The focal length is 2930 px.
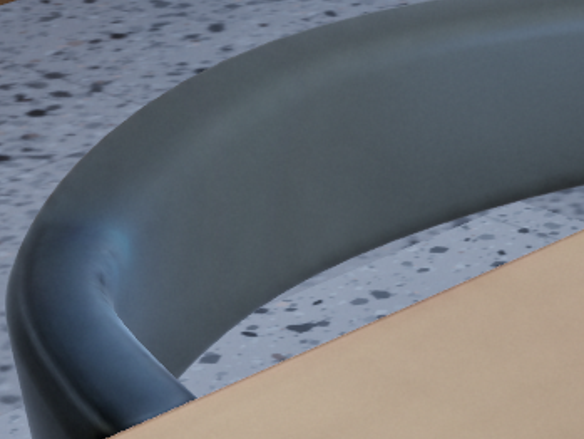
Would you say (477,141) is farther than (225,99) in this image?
Yes

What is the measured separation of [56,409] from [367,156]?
0.991ft

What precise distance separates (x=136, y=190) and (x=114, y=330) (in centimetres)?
11.7

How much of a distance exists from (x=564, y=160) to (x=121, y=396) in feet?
1.239

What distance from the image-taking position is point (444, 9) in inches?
51.70

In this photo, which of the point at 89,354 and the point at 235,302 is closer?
the point at 89,354

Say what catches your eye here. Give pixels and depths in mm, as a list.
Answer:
- chair [310, 139]: 1250 mm

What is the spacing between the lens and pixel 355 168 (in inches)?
50.12

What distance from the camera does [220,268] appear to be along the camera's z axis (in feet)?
3.920

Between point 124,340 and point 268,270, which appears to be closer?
point 124,340

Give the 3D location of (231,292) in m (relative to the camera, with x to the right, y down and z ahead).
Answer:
(-0.025, 0.030, 1.204)

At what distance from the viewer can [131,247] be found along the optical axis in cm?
112.2

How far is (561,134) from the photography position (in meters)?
1.327

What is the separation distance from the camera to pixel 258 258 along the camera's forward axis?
1.223 m

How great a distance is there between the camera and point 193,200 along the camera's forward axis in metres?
1.174

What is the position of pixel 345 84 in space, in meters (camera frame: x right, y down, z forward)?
(0.023, -0.058, 1.263)

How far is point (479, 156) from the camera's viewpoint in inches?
51.62

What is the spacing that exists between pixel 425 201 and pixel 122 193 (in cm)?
20.4
